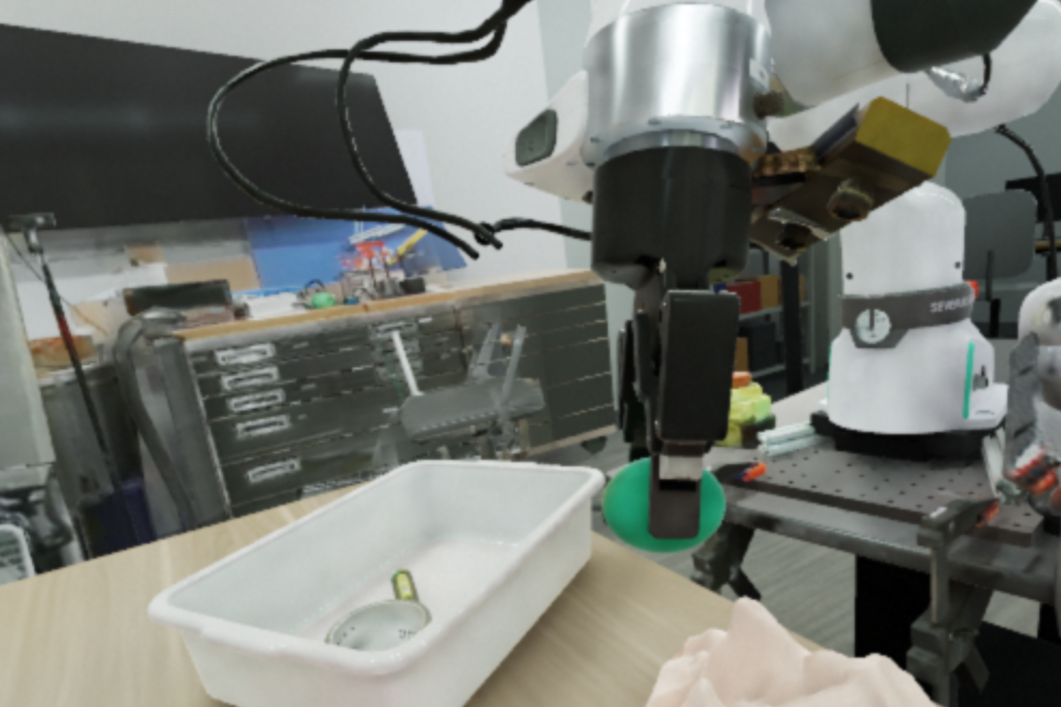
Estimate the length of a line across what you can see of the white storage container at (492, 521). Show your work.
True size ≈ 34.5 cm
Opposite edges: (230, 702), (590, 514)
Size in pixels = sqrt((590 - 230)^2 + (702 - 514)^2) = 406 px
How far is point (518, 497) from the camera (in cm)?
72.1
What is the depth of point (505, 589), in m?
0.510
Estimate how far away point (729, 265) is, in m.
0.283
